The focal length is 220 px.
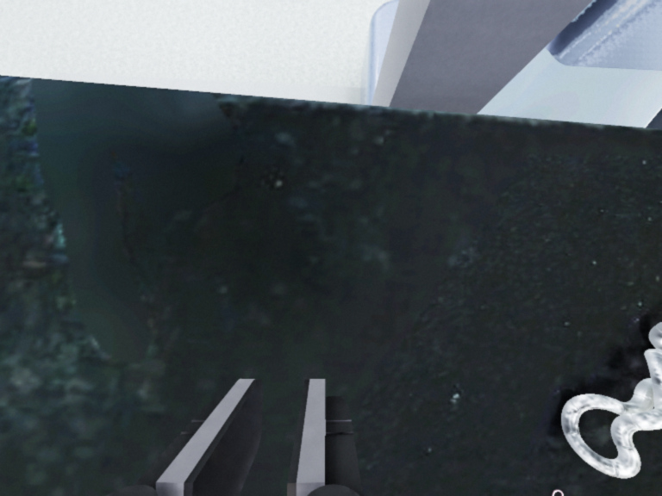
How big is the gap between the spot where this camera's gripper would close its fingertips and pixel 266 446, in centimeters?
13.0

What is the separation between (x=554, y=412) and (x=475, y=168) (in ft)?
0.608

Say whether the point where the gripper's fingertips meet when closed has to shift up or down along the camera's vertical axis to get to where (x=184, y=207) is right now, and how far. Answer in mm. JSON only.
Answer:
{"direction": "up", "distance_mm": 84}

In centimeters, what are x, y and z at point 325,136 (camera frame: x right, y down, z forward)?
(-0.4, -8.4, 16.9)

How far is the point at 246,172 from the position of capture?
0.549ft

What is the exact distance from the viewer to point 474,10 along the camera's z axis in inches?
8.34

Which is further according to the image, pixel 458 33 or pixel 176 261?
pixel 458 33

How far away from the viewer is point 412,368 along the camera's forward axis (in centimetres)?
16.2

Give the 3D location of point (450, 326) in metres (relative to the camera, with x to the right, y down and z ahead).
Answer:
(0.087, 0.057, 0.163)

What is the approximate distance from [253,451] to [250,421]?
0.038 feet

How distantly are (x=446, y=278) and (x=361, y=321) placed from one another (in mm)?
70

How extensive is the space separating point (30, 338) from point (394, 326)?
0.863 ft

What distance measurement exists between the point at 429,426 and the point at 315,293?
4.91 inches

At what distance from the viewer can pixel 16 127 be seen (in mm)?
168

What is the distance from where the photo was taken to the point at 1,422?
160mm

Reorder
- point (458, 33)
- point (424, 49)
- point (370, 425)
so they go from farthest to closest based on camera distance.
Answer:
point (424, 49) → point (458, 33) → point (370, 425)

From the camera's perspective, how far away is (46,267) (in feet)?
0.539

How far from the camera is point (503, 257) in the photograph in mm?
165

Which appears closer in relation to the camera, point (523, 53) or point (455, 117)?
point (455, 117)

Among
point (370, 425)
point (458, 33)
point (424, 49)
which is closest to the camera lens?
point (370, 425)

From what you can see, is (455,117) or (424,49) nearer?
(455,117)

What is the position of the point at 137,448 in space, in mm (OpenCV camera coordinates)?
(-137, 142, 159)

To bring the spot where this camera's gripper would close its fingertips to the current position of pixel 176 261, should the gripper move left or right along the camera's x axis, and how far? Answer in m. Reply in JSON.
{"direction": "left", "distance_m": 0.097}

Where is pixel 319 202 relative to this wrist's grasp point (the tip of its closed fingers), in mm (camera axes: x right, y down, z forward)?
(7, -87, 98)

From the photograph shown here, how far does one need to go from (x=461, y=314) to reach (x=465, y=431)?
8.3cm

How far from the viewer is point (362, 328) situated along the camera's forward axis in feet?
0.535

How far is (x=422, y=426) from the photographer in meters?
0.160
